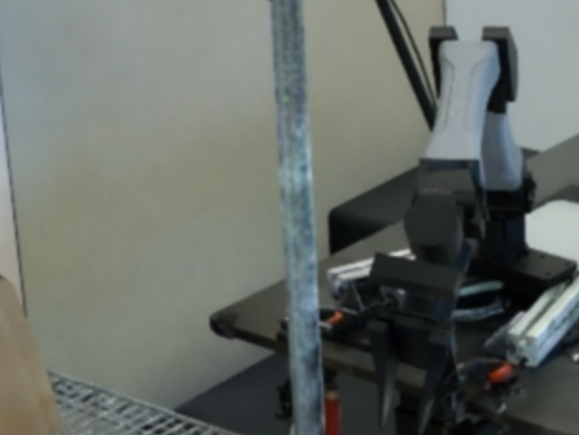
Where along the depth axis is the spot at pixel (293, 127), counting from the camera? 1.76 m
Looking from the camera, how much further away is the spot at pixel (578, 291) than the spot at pixel (276, 52)? 1.12 m
The spot at pixel (166, 201) — depth? 3.83 m
How far is the spot at pixel (202, 89) from me, looking through this camera? 3.84 m
